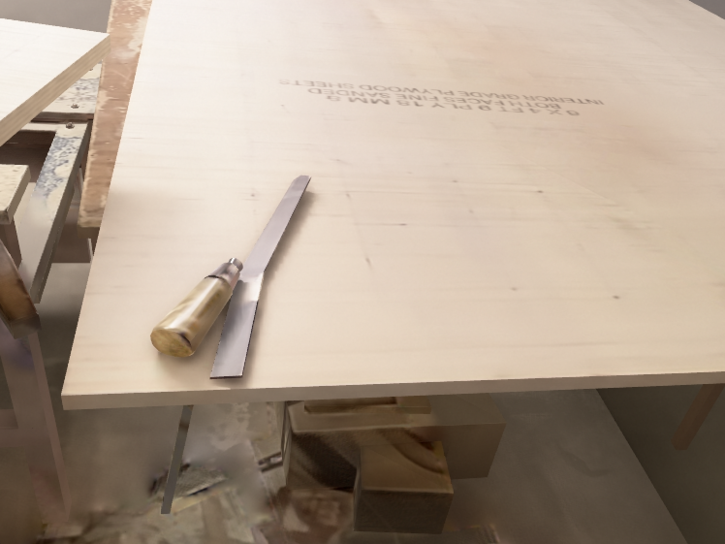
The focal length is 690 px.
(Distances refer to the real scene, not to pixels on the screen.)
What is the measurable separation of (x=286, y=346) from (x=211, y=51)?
626 millimetres

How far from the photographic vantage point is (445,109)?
3.061 feet

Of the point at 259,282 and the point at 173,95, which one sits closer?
the point at 259,282

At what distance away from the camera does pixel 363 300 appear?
0.572 metres

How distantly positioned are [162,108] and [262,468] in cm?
76.0

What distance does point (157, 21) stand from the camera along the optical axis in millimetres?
1065

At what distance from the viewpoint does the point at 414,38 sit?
1.162 m

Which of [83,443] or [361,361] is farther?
[83,443]

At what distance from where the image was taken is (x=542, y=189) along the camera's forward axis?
0.778 meters

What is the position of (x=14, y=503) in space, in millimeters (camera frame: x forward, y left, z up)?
(1199, 604, -401)

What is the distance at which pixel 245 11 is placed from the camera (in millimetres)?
1164

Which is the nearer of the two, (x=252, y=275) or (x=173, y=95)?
(x=252, y=275)

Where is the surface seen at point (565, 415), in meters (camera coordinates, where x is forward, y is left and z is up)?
(1.532, -0.449, -0.318)

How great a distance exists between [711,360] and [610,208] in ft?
0.788

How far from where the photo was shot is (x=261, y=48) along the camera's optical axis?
3.372 ft

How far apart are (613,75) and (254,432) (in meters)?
0.936

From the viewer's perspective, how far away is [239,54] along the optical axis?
0.997 metres
